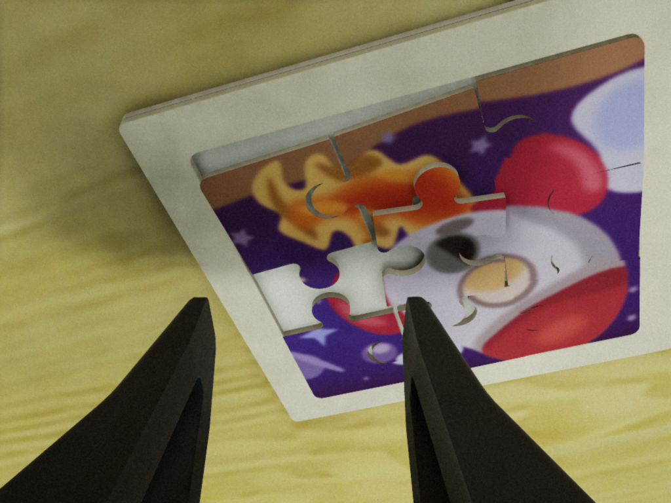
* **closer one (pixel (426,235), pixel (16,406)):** pixel (426,235)
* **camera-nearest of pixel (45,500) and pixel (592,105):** pixel (45,500)
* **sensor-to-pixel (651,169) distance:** 5.7 inches
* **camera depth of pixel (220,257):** 6.2 inches
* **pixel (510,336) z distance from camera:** 7.1 inches
